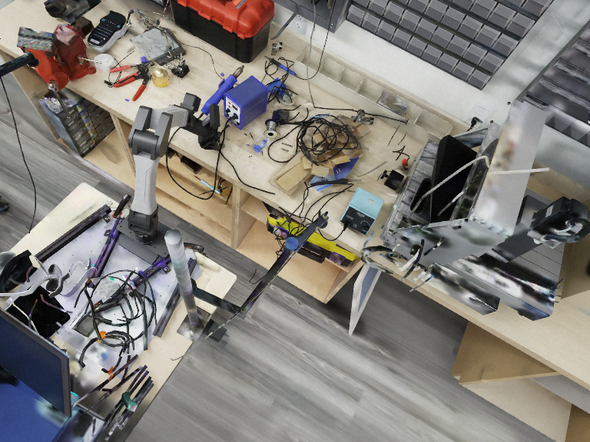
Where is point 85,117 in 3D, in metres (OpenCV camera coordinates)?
(-1.136, -0.565, 2.165)

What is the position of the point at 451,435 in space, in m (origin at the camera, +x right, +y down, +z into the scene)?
(0.836, 1.149, 2.133)

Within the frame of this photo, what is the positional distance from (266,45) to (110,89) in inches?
28.17

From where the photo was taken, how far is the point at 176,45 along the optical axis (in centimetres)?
172.5

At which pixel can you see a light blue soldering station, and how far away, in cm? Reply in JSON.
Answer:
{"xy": [365, 207], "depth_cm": 146.6}

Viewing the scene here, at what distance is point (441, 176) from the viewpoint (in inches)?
56.88

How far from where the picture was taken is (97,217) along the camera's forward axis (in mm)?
1368

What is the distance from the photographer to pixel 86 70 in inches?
63.63

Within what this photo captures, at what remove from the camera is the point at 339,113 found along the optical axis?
174.6 cm

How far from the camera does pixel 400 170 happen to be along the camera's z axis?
1.664 meters

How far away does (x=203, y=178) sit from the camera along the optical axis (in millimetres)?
1854

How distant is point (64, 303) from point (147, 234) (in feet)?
1.081

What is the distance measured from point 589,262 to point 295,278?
133.2 cm

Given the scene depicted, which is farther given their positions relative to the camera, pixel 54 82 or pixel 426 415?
pixel 426 415

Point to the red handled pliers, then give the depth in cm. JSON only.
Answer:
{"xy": [142, 76], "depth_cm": 165.6}

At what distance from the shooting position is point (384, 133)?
5.695 ft

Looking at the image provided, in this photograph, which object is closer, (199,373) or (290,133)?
(290,133)

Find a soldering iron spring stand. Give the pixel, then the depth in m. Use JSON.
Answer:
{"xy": [180, 72], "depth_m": 1.681}

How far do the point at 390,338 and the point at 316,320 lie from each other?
17.42 inches
